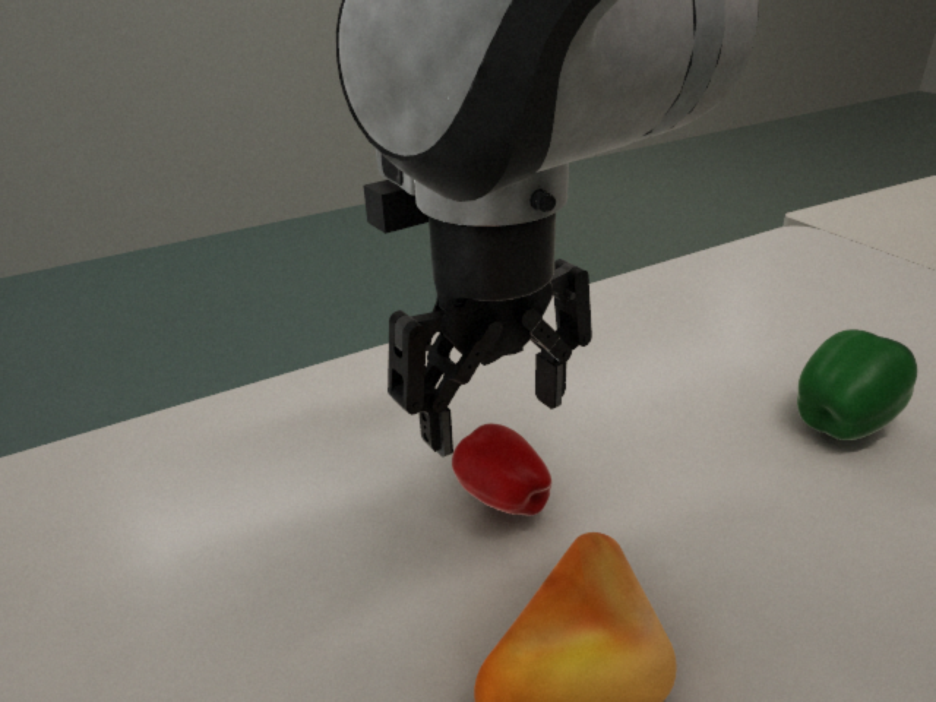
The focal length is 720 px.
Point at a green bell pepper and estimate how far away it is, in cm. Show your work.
Location: (870, 370)
Edge pixels: (838, 438), (873, 333)
Apparent span = √((873 − 838)² + (438 − 333)²) = 111 px
Physical span ≈ 9.1 cm
Depth = focal length × physical span ÷ apparent span = 720 × 9.1 ÷ 111 = 59.0 cm
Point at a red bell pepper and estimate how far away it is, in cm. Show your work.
Location: (503, 476)
Edge pixels: (466, 436), (540, 510)
Apparent span = √((540 − 466)² + (510 − 436)²) = 105 px
Physical span ≈ 7.3 cm
Depth = focal length × physical span ÷ apparent span = 720 × 7.3 ÷ 105 = 50.1 cm
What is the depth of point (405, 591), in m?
0.471
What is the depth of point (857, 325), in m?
0.757
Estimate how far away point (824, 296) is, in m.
0.816
